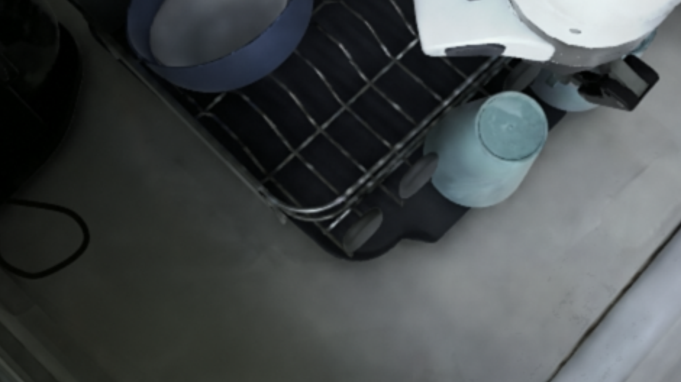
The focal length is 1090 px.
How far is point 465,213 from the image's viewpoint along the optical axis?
3.057 ft

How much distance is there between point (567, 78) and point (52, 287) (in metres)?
0.525

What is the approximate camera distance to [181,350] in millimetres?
944

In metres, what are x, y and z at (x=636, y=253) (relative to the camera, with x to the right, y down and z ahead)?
(0.249, 0.053, 0.917)

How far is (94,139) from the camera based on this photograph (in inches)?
40.62

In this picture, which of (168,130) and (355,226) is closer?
(355,226)

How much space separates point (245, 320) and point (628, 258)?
33.0 centimetres

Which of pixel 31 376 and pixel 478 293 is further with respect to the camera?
pixel 478 293

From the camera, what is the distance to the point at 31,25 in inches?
37.61

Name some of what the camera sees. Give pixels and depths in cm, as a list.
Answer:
- dish rack (371, 216): 81.8 cm

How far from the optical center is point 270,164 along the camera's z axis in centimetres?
97.0

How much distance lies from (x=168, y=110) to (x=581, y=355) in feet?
1.448

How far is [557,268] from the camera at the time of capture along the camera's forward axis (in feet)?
3.027

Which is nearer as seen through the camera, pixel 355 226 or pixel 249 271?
pixel 355 226

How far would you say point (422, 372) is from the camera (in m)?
0.908

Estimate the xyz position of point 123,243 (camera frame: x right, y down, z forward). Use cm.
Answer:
(-19.8, 4.8, 98.9)

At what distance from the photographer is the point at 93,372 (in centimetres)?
94.8

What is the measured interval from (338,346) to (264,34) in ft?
0.891
